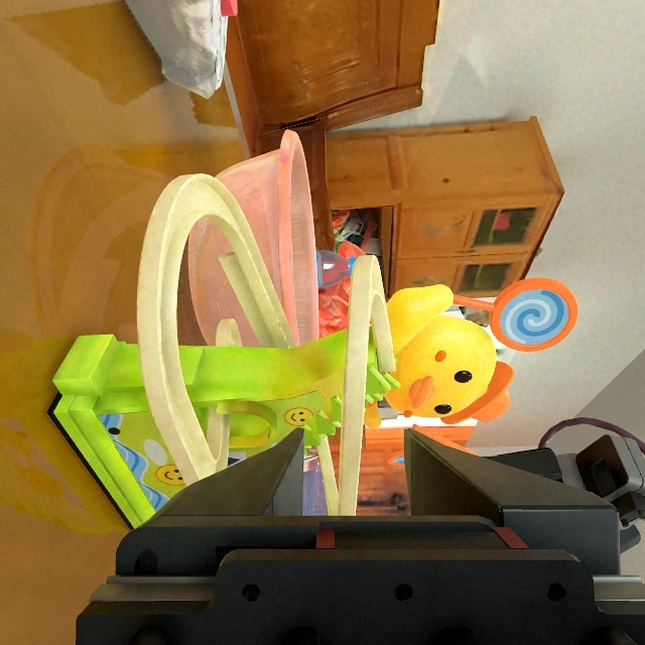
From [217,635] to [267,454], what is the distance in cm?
5.9

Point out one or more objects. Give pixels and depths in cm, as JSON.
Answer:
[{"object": "toy slide track", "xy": [139, 457], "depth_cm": 25.1}, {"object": "toy lollipop", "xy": [554, 311], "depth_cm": 23.8}]

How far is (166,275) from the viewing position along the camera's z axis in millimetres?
159

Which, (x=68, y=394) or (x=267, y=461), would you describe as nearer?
(x=267, y=461)

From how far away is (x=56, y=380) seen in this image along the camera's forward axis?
0.225 meters

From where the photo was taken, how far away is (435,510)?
0.118m

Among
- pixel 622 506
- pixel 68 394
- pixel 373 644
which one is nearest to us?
pixel 373 644

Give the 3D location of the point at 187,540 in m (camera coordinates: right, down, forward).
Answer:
(-0.021, 0.034, 0.074)

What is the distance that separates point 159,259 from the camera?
0.145 m

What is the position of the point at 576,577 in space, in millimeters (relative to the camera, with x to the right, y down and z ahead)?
(33, 34, 63)

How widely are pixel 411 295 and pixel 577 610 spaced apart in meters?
0.182

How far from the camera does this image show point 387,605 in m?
0.063

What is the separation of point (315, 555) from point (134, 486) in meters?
0.237

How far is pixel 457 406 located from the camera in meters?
0.273

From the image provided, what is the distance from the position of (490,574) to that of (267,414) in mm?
172

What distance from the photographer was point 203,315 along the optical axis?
0.401 m

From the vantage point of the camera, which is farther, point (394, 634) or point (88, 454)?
point (88, 454)

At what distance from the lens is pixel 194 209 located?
7.27 inches
